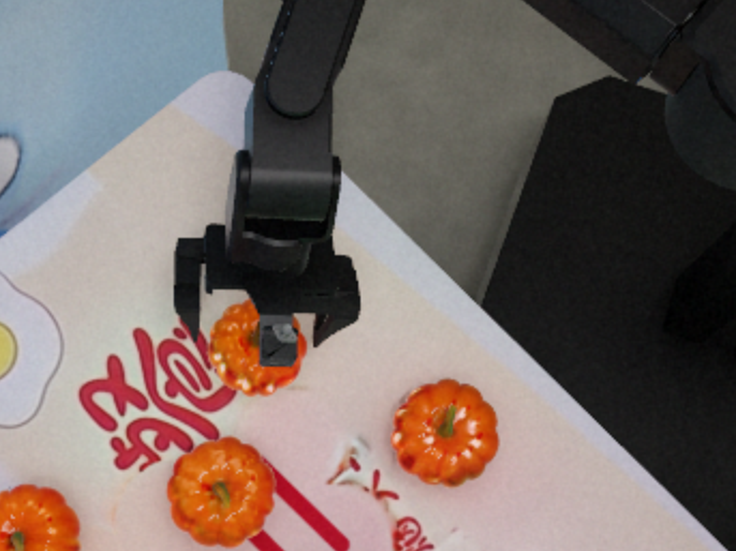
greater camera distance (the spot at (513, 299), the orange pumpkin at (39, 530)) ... the spot at (513, 299)
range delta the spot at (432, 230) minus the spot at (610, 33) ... 3.2 ft
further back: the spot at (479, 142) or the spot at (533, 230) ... the spot at (479, 142)
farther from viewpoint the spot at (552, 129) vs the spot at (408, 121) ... the spot at (408, 121)
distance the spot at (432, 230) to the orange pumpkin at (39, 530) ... 3.4 ft
